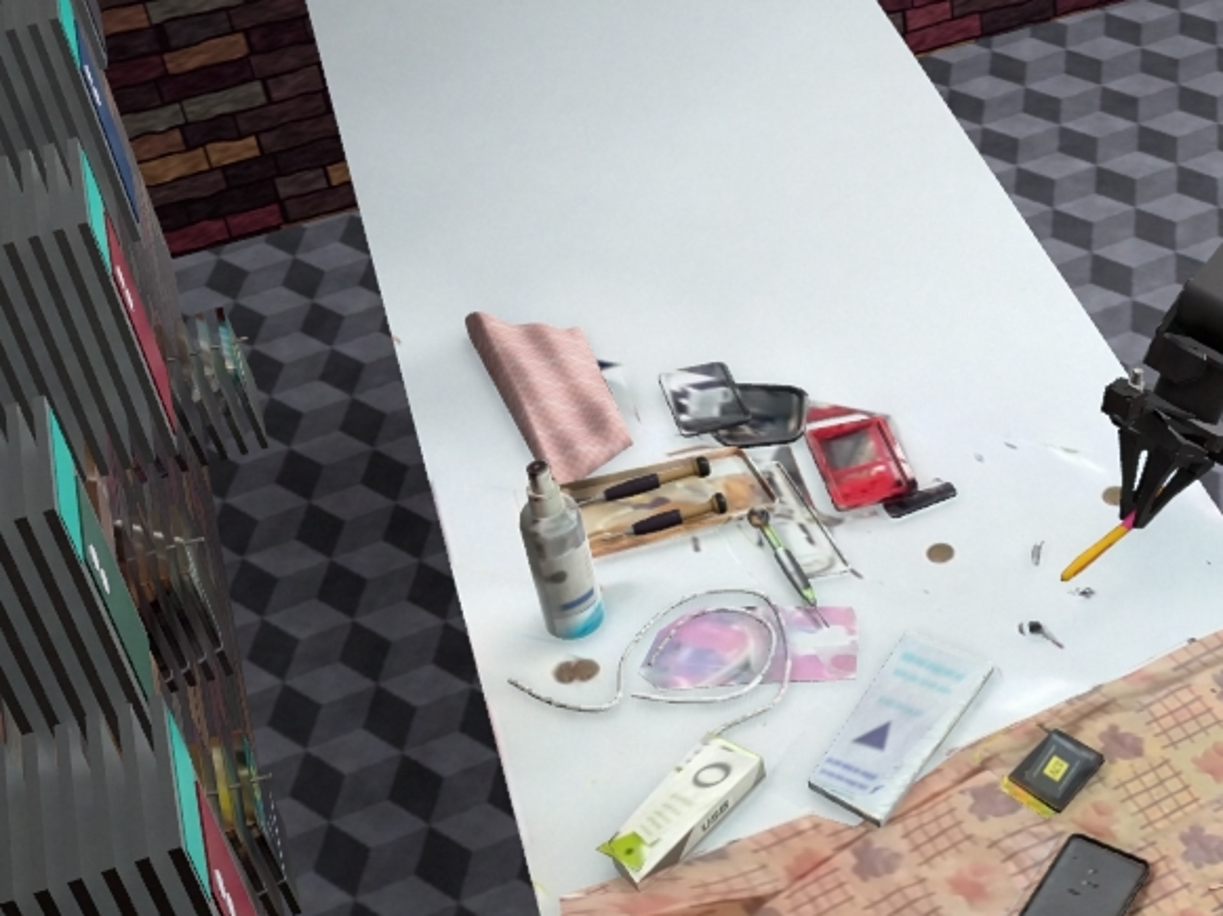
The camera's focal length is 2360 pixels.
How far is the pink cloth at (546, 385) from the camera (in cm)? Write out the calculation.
Physical size ≈ 9.5 cm
Opposite edges: (506, 406), (595, 361)
Size in pixels = √((595 - 506)² + (406 - 361)²) = 100 px
Depth = focal length × physical size / size in pixels = 2360 × 9.5 / 100 = 224.2 cm
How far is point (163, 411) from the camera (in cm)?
165.4
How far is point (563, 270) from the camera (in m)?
2.261
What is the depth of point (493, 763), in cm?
276.2
